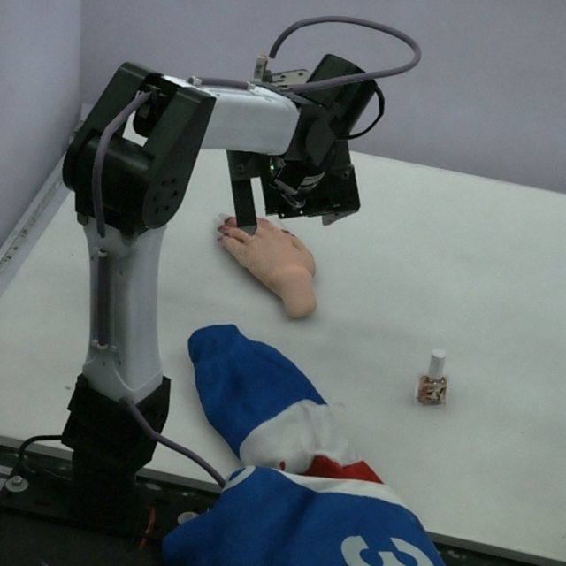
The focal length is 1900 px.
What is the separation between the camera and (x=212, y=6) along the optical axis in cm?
243.5

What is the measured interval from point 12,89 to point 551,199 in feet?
2.299

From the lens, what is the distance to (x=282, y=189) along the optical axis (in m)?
1.919

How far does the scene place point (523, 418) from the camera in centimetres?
205.0

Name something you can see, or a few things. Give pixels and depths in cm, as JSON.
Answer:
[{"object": "clear container", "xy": [440, 393], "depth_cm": 204.0}, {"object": "white cylinder", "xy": [439, 360], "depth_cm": 201.8}]

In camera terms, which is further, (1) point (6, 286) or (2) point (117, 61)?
(2) point (117, 61)

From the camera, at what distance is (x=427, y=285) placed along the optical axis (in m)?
2.249

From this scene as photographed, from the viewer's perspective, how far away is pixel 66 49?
8.052ft

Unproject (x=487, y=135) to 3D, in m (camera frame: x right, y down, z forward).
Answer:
(0.264, -0.190, 2.444)

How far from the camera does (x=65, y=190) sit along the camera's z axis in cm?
238.8

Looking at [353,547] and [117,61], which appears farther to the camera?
[117,61]

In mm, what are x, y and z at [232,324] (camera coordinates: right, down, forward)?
(-55, 45, 2062)

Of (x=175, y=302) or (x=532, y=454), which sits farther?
(x=175, y=302)

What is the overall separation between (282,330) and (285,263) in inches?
3.67

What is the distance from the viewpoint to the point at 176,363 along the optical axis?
2078 mm

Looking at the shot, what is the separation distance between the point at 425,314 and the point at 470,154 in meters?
0.344

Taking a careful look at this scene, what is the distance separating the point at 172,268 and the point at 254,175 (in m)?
0.261

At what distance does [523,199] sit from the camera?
7.979 feet
